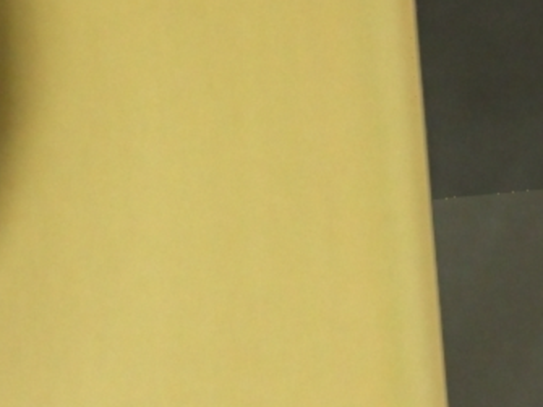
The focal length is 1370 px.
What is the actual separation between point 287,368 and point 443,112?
763mm

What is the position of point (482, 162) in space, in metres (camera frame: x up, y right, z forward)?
(0.031, 0.162, 1.073)

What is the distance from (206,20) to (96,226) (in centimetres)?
5.8

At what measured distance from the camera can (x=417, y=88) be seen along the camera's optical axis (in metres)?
0.339

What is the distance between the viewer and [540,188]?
1.067 metres

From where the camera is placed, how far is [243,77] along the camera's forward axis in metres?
0.344

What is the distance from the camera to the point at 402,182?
33.7cm

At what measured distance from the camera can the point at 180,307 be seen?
0.340 metres

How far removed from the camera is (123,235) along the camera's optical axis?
0.343m

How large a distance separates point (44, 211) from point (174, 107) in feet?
0.138

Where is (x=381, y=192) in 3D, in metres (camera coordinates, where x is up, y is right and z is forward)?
(0.003, 0.027, 0.338)

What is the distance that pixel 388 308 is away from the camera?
33.5 centimetres

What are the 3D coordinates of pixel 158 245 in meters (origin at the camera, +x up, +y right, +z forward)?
(-0.010, -0.028, 0.342)

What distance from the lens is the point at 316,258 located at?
1.108 feet

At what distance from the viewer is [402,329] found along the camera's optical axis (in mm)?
334
